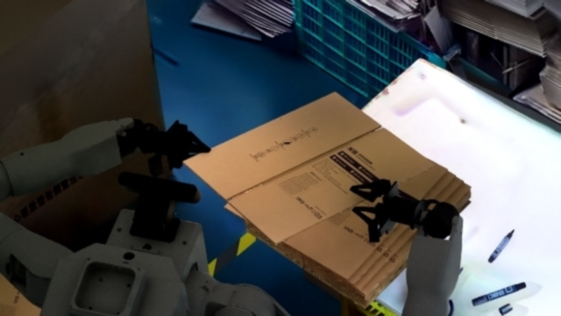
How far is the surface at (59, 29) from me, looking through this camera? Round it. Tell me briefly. Roughly 4.4 metres from the viewpoint.
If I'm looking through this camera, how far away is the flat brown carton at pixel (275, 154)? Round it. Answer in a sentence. Its depth is about 3.9 metres.
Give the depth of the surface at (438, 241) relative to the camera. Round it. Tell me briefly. Close to 3.6 metres.
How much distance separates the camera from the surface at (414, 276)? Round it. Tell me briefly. About 3.6 metres from the camera.
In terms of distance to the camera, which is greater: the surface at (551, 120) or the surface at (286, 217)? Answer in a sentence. That's the surface at (551, 120).
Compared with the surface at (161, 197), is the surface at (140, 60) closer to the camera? No
